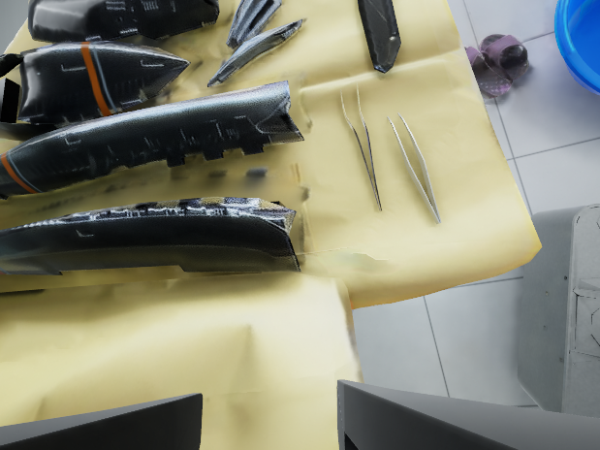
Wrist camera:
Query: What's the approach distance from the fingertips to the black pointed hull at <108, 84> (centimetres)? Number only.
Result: 13.1
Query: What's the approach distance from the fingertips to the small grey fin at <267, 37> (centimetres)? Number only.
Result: 13.9
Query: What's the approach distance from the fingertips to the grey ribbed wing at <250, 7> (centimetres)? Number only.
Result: 14.2
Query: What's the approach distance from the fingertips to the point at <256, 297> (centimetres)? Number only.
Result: 14.3
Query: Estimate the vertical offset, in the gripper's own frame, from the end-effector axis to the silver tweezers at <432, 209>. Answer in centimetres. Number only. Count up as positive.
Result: 7.4
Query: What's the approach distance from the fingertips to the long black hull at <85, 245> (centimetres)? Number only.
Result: 13.0
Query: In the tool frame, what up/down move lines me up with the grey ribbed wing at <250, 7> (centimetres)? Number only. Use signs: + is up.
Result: 27.3
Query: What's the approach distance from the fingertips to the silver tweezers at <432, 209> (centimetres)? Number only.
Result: 11.1
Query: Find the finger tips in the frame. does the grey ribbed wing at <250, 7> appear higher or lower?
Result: higher
